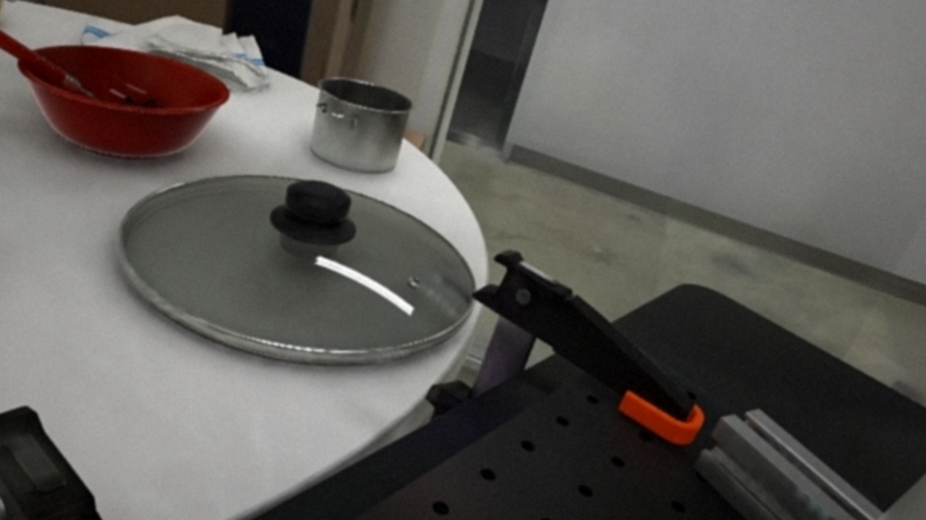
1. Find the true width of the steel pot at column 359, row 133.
Around 8.7 cm
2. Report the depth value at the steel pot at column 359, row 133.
Around 69.3 cm
